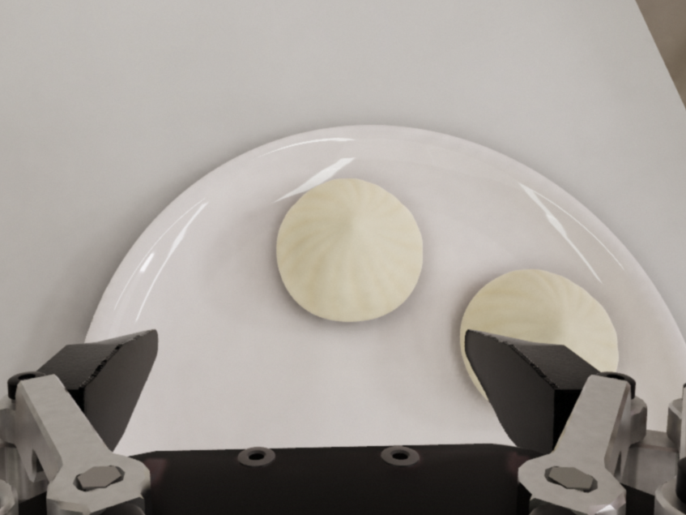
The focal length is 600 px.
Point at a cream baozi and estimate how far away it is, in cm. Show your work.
Position in the image: (343, 249)
Endpoints: (276, 250), (422, 250)
Size in pixels = 422 − 276 = 146 px
Physical size ≈ 8.0 cm
Depth = focal length × physical size / size in pixels = 600 × 8.0 / 146 = 32.9 cm
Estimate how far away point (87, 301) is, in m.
0.35
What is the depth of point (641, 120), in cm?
40.6
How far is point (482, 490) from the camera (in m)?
0.07
